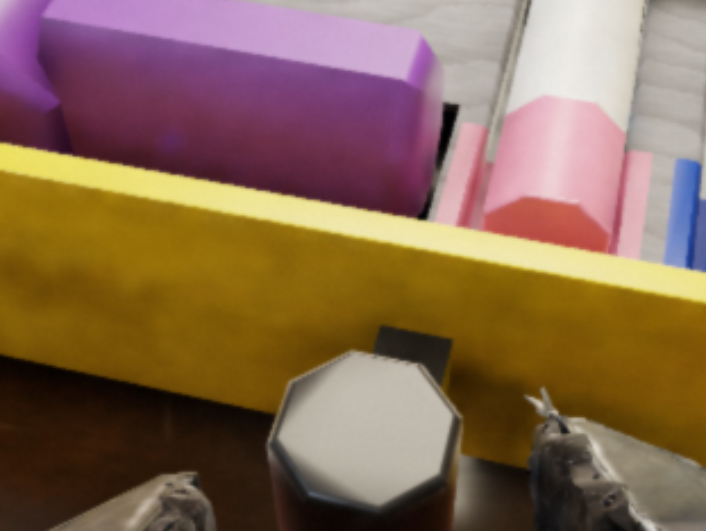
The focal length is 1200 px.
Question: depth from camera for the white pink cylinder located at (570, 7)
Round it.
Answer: 17 cm.

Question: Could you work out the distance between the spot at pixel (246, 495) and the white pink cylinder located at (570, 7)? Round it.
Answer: 8 cm.

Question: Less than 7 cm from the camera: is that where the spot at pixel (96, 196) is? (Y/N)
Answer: N.

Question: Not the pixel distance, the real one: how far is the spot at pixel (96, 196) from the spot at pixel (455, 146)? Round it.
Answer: 6 cm.

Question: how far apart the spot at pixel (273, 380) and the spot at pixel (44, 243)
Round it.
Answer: 3 cm.

